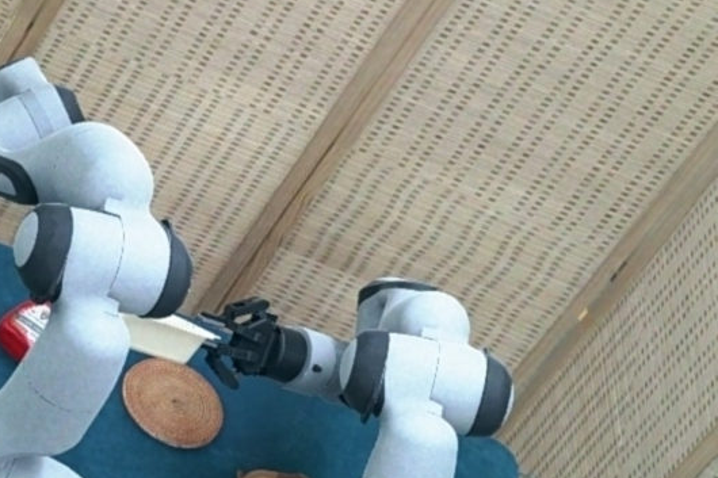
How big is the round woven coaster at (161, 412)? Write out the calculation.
True size ≈ 15.6 cm
Edge pixels: (127, 372), (218, 433)
Size in the image = √((218 − 127)² + (433 − 372)²) = 110 px
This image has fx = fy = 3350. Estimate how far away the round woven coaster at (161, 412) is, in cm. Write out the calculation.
Depth = focal length × true size ÷ size in the image = 3350 × 15.6 ÷ 110 = 475.1 cm
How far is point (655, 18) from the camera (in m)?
4.801
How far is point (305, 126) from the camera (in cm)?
501.8
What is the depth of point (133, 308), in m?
3.973
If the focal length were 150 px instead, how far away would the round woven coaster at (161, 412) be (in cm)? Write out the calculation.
Depth = focal length × true size ÷ size in the image = 150 × 15.6 ÷ 110 = 21.3 cm
